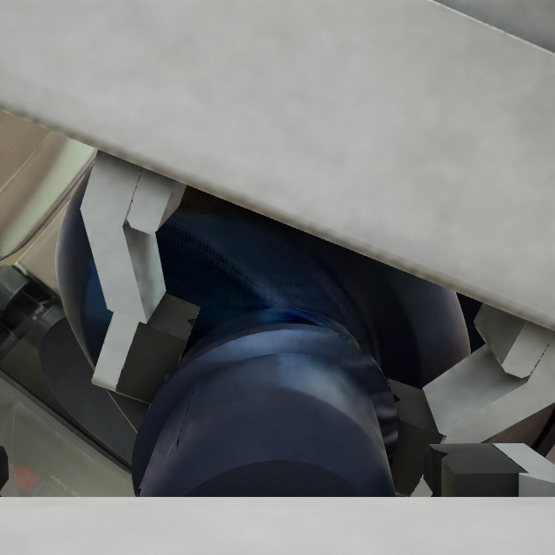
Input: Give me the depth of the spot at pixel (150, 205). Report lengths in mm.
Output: 110
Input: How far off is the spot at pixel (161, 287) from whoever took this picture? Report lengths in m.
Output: 0.13
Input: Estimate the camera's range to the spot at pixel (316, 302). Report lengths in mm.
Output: 145
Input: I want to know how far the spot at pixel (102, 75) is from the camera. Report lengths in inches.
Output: 4
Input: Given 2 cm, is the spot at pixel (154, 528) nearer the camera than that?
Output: no
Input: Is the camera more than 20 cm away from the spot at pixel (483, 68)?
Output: no
